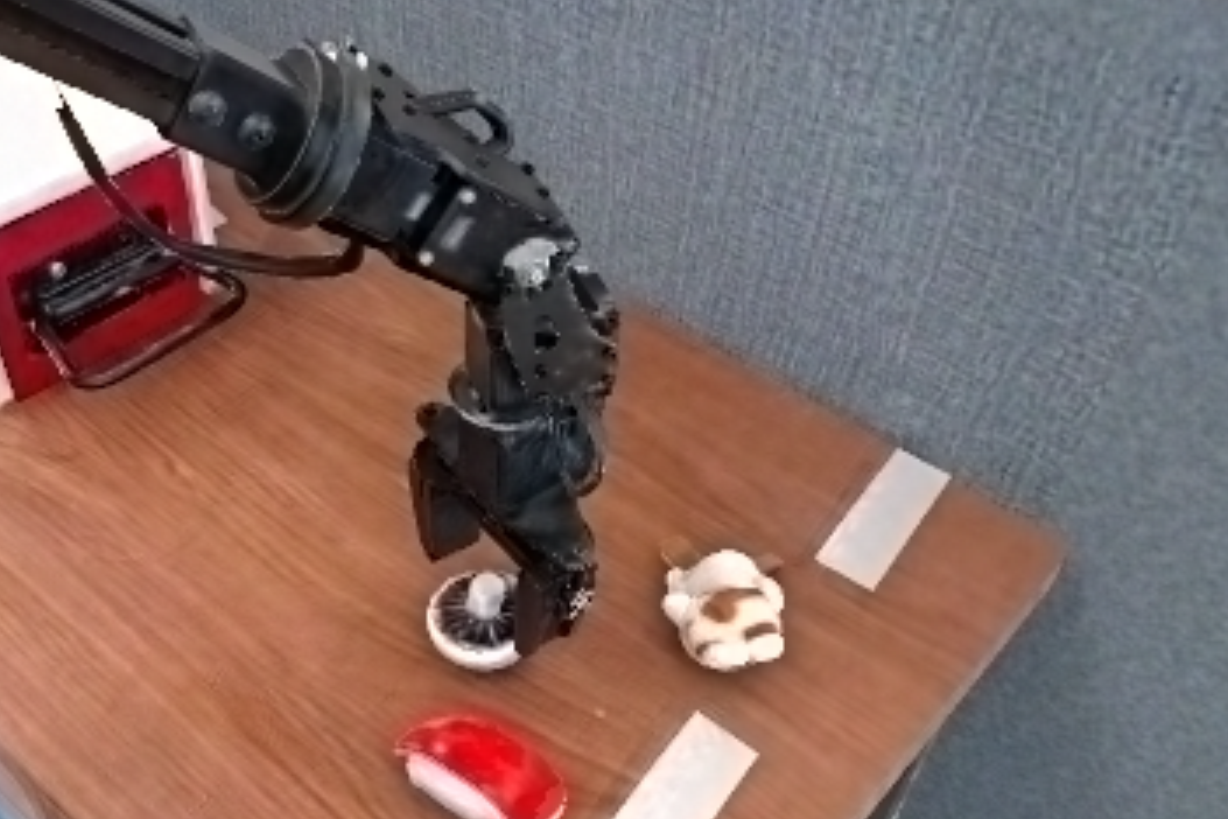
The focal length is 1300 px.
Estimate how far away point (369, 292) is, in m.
0.700
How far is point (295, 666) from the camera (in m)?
0.533
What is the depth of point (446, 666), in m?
0.537
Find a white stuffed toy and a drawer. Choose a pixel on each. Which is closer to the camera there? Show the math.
White stuffed toy: pixel (715, 624), depth ≈ 52.2 cm
Drawer: pixel (47, 299), depth ≈ 60.0 cm
Comparison: 52.2 < 60.0
Closer to the camera: white stuffed toy
